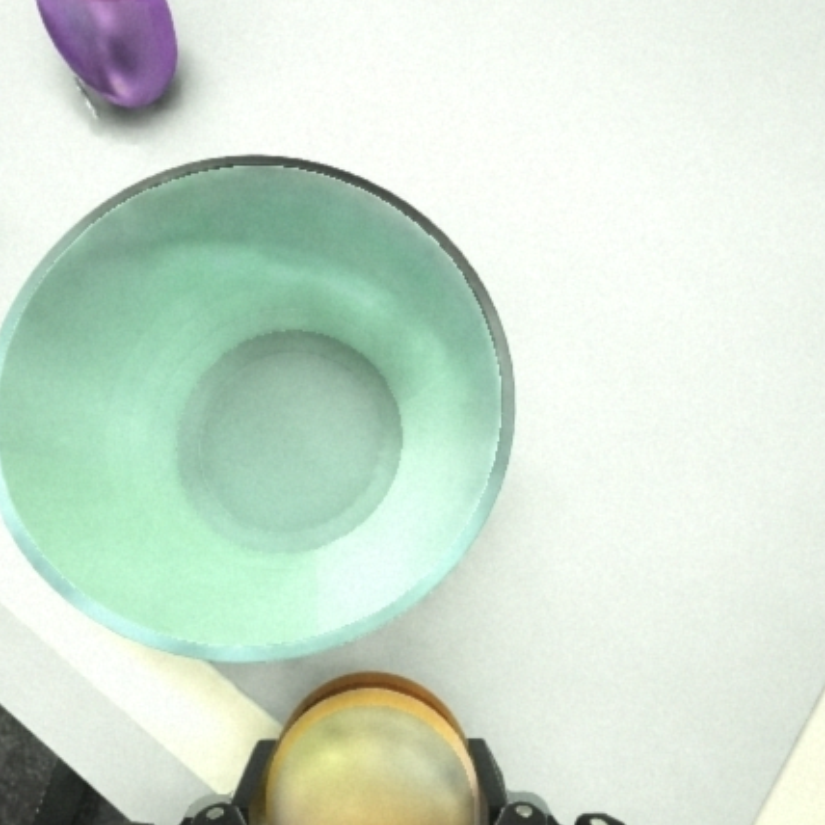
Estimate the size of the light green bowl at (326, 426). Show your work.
Real size ~ 16.2 cm
Edge pixels: (17, 294), (481, 526)
Size in the image = sqrt((481 - 17)**2 + (526 - 294)**2) = 519 px
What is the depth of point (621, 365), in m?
0.237
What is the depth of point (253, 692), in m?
0.210
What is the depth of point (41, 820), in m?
0.828
